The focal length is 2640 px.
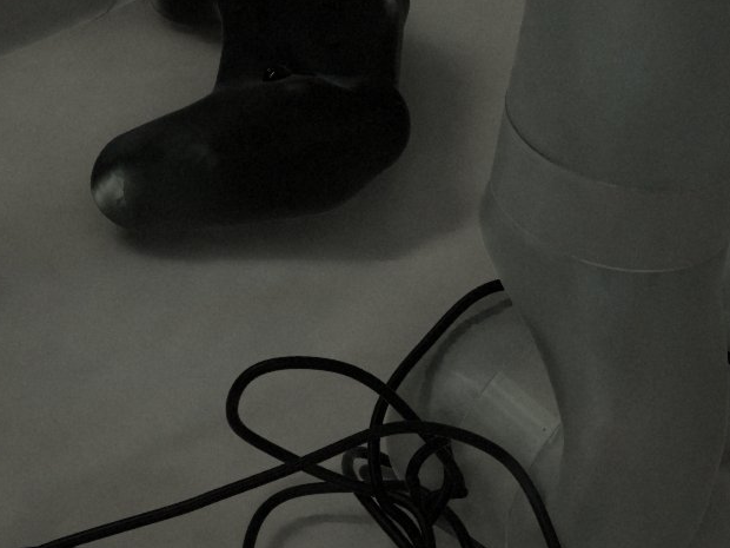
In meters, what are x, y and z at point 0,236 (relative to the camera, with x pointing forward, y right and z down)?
(0.934, -0.129, -0.013)

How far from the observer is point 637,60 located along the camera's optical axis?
702 millimetres

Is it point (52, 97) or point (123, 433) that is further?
point (52, 97)

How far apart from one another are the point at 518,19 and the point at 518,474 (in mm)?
310

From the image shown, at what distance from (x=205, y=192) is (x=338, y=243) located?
55 millimetres

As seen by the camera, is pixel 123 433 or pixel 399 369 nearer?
pixel 399 369

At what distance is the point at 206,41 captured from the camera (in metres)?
1.021

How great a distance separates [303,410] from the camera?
87.5 cm

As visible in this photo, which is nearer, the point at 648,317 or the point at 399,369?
the point at 648,317

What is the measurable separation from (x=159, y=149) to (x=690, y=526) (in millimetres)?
231

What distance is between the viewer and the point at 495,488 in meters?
0.790

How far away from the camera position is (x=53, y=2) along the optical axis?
1.710 ft

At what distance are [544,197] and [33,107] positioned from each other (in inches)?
12.27

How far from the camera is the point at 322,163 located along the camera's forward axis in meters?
0.909

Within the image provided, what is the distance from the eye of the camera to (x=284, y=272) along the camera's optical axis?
0.925 meters

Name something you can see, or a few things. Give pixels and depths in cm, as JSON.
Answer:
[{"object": "black game controller", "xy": [303, 100], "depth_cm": 91.2}]

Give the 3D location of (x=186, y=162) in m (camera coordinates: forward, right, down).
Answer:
(0.908, -0.061, -0.038)

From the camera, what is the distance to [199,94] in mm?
997
